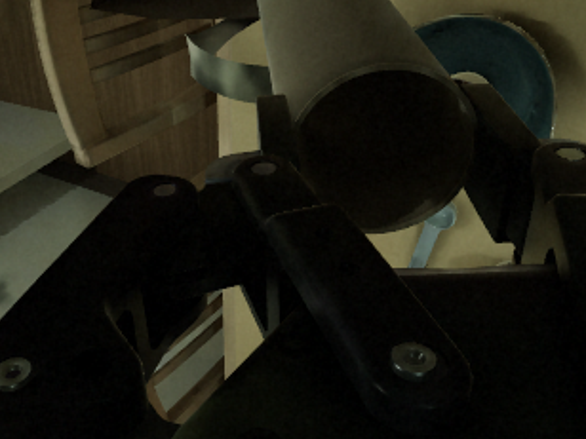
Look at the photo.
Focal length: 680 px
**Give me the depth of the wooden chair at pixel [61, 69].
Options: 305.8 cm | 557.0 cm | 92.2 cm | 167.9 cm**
92.2 cm

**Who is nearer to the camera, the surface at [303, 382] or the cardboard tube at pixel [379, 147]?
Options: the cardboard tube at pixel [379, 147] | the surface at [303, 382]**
the surface at [303, 382]

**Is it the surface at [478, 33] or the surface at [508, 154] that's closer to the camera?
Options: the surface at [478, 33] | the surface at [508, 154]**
the surface at [508, 154]

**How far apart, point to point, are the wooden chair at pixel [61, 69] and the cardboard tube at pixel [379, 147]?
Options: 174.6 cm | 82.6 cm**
82.6 cm

